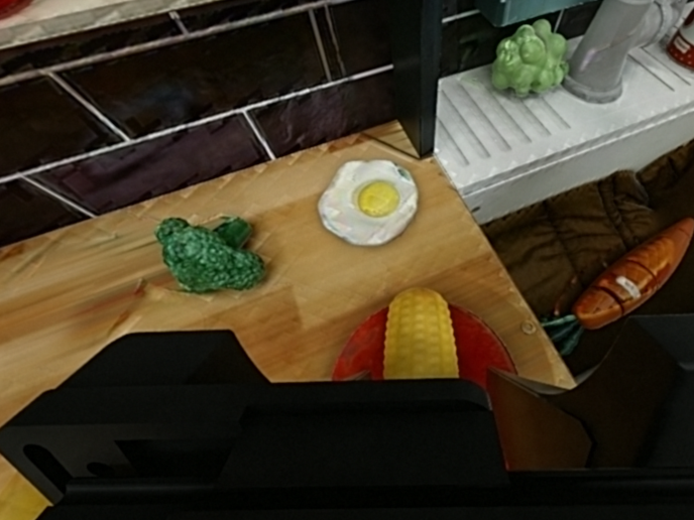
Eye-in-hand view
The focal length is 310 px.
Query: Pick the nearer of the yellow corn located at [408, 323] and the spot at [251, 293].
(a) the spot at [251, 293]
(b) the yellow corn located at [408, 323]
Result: (b) the yellow corn located at [408, 323]
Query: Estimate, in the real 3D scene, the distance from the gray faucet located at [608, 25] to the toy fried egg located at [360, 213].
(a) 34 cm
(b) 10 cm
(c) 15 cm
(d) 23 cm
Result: (d) 23 cm
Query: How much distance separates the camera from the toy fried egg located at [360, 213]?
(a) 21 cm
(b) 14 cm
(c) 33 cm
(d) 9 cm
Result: (a) 21 cm
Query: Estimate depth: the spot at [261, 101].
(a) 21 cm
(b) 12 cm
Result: (a) 21 cm
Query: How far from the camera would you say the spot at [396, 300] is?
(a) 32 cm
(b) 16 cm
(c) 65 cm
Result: (b) 16 cm
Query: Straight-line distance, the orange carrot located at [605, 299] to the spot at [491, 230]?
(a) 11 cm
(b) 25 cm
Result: (a) 11 cm
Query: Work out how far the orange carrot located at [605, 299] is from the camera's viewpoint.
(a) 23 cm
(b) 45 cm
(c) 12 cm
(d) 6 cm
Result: (a) 23 cm
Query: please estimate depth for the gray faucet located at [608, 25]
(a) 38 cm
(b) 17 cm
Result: (b) 17 cm
